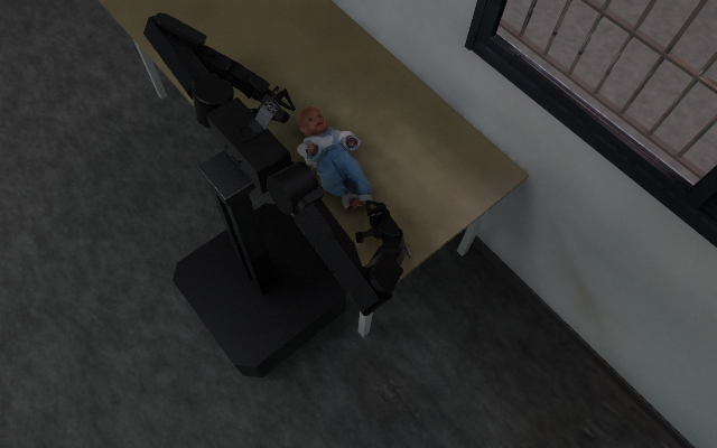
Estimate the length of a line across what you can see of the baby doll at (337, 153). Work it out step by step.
Physical span ≈ 18.9 cm
Edge pixels: (316, 169), (358, 139)
Apparent span = √((358 − 316)² + (169 − 139)²) = 52 px
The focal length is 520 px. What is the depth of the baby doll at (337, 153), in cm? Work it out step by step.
Depth = focal length × physical span ÷ apparent span = 520 × 18.9 ÷ 52 = 189.0 cm
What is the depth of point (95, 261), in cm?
258.1
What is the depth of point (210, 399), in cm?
229.6
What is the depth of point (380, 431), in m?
2.26
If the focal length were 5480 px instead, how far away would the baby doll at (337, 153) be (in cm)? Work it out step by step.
Depth = focal length × physical span ÷ apparent span = 5480 × 18.9 ÷ 52 = 1991.8 cm
